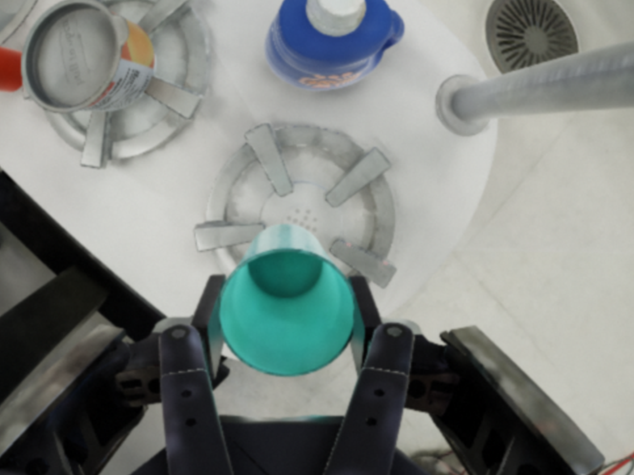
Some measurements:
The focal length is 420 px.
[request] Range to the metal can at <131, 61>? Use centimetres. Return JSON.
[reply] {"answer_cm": 20.2}
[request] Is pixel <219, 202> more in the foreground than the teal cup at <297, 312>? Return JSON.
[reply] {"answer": false}
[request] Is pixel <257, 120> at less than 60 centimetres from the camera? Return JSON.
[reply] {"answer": true}
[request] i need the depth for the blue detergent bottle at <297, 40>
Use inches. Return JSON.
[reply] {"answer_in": 6.9}
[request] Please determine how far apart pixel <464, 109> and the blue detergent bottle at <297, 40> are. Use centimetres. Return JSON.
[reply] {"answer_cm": 13.3}
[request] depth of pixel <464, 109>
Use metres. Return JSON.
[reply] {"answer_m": 0.257}
